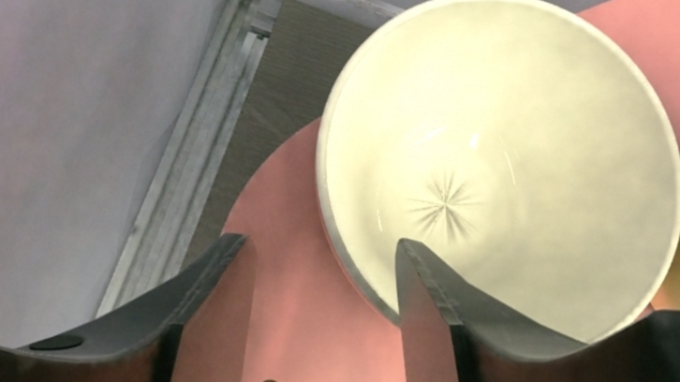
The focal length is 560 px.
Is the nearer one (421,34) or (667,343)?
(667,343)

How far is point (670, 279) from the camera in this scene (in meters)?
0.201

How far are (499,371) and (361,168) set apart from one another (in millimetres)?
152

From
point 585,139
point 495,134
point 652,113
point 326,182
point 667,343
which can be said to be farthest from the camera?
point 495,134

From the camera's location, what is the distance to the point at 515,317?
9.1 cm

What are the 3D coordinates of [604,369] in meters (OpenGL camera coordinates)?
(0.021, -0.014, -0.043)

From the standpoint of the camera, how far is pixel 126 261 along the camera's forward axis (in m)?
0.589

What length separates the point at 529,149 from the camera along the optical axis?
8.88 inches

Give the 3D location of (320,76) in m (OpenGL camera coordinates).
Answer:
(-0.021, 0.127, -0.628)

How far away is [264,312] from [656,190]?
143 mm

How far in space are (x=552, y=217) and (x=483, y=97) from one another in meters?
0.054

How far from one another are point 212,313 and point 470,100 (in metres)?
0.153

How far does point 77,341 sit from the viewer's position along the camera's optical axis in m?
0.075

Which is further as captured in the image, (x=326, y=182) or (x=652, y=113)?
(x=652, y=113)

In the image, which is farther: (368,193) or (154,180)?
(154,180)

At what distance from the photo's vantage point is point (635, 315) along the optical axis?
163 millimetres

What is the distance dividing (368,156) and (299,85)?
16.51 inches

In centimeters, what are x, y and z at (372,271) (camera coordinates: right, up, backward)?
(1.2, -2.9, -19.8)

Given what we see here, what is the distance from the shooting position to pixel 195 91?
63.9 centimetres

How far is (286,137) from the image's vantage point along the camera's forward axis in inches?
23.92

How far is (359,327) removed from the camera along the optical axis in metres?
0.216

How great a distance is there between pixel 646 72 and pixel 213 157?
450mm

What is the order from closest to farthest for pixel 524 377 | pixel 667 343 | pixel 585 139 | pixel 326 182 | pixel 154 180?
pixel 667 343, pixel 524 377, pixel 326 182, pixel 585 139, pixel 154 180
